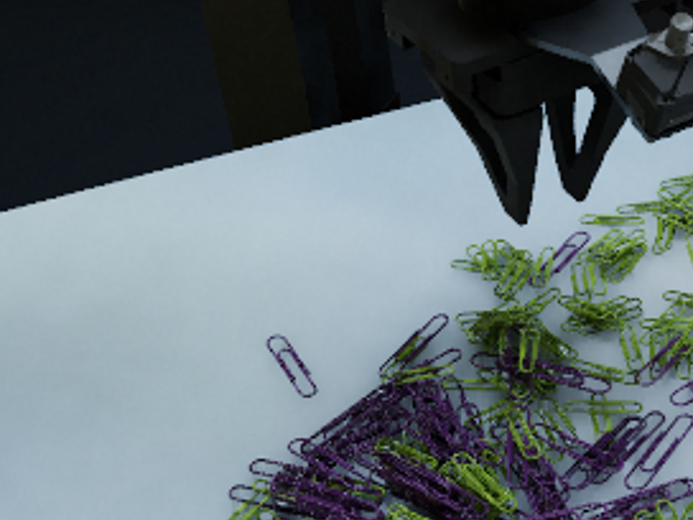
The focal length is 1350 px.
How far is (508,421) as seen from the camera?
552mm

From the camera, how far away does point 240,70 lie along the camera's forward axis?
1040mm

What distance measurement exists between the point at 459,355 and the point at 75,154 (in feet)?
6.053

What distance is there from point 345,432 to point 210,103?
1.915 meters

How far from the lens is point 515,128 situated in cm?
51.8

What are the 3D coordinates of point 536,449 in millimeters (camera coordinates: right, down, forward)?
(77, 77, 542)

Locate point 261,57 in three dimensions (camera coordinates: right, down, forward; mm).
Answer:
(-62, -150, 1023)

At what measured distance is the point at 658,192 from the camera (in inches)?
26.70

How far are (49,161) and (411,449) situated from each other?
6.202 feet

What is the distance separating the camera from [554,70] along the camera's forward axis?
51.4 cm

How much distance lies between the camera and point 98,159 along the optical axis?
2.332 meters

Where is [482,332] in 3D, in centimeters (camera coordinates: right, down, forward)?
(6.1, 3.3, 60.0)

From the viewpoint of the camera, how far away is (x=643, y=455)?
53.6 centimetres

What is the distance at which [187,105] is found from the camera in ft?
8.009

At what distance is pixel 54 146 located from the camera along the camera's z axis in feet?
7.837

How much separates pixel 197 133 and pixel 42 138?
28.1cm
